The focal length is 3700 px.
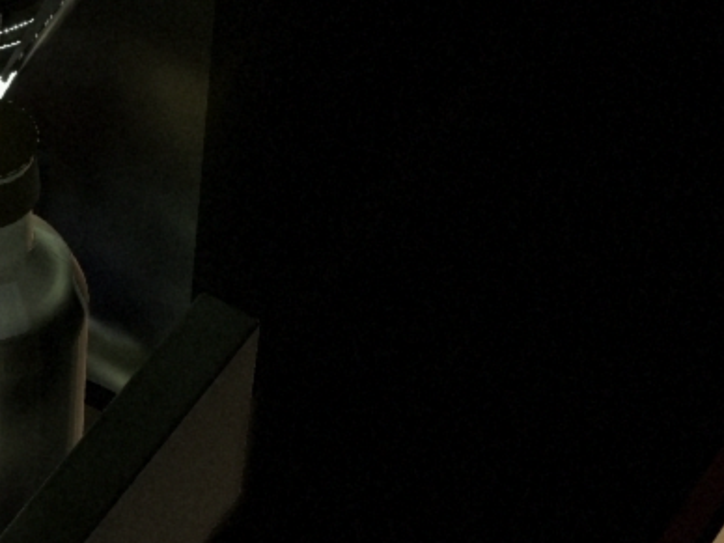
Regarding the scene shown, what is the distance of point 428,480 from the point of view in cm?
167.5

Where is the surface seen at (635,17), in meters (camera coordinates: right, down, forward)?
(0.118, -0.109, 1.594)

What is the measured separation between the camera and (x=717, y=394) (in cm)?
228.8

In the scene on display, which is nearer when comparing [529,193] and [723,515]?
[529,193]

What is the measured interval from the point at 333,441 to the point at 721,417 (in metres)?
0.893

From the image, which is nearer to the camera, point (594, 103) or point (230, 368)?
point (230, 368)

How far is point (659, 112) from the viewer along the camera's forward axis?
1733 mm

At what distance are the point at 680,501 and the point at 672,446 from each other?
0.447 feet

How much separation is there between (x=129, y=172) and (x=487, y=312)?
0.433 metres

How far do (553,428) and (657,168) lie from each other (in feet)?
0.526

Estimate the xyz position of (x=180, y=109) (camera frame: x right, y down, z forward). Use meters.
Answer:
(-0.057, -0.051, 1.169)

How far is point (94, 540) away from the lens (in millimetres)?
1163

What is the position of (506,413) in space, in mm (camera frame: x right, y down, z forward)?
(69, 67, 1756)

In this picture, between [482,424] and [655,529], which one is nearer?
[482,424]

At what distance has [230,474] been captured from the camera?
126.9cm

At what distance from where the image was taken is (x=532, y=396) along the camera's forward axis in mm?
1791

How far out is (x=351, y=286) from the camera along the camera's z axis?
1.394 m

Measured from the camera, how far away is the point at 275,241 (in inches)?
51.09

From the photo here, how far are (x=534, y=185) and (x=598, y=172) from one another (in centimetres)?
10.4

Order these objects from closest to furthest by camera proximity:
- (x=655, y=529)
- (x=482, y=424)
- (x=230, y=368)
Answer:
(x=230, y=368)
(x=482, y=424)
(x=655, y=529)

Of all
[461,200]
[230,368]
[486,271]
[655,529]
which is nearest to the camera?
[230,368]

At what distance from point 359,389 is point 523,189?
0.136 m

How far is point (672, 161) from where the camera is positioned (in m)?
1.816
